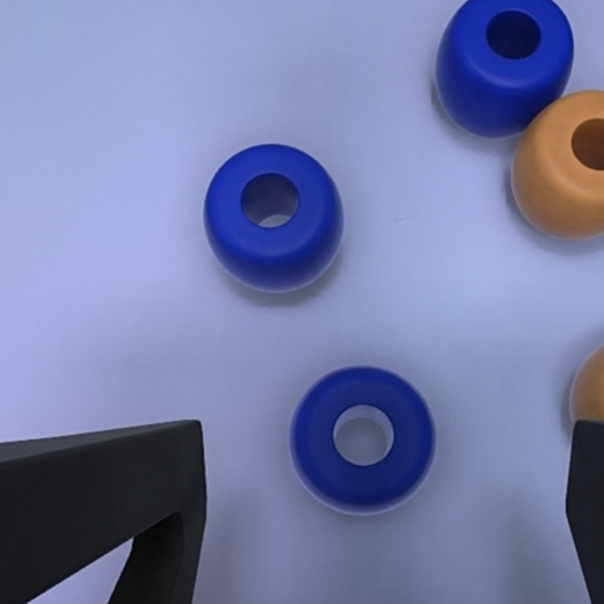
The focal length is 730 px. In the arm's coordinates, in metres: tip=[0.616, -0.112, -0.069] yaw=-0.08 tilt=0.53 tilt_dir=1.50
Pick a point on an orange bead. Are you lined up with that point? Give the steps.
Orange bead: pixel (557, 179)
Where the gripper would land: (377, 472)
Offset right in the picture ≈ 0.035 m
Offset up in the picture ≈ 0.056 m
Picture right, in the arm's axes = (cos(yaw), sin(yaw)) = (cos(-0.08), sin(-0.08)) = (0.997, -0.080)
Picture up, in the arm's axes = (-sin(yaw), cos(yaw)) = (0.080, 0.997)
Move = offset right · picture right + offset up · picture up = 0.035 · (0.997, -0.080) + 0.056 · (0.080, 0.997) = (0.039, 0.053) m
Target = tip + move = (0.616, -0.112) + (0.039, 0.053) = (0.655, -0.059) m
Distance to move = √(0.039² + 0.053²) = 0.066 m
Lined up (within 0.02 m)? 0.066 ≥ 0.02, so no
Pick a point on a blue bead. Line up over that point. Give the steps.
Blue bead: pixel (328, 398)
Where the gripper would land: (377, 472)
Offset right in the picture ≈ -0.009 m
Offset up in the picture ≈ 0.013 m
Picture right, in the arm's axes = (cos(yaw), sin(yaw)) = (cos(-0.08), sin(-0.08)) = (0.997, -0.080)
Picture up, in the arm's axes = (-sin(yaw), cos(yaw)) = (0.080, 0.997)
Move = offset right · picture right + offset up · picture up = -0.009 · (0.997, -0.080) + 0.013 · (0.080, 0.997) = (-0.008, 0.014) m
Target = tip + move = (0.616, -0.112) + (-0.008, 0.014) = (0.608, -0.098) m
Distance to move = √((-0.008)² + 0.014²) = 0.016 m
Lined up to begin with (within 0.02 m)? 0.016 < 0.02, so yes
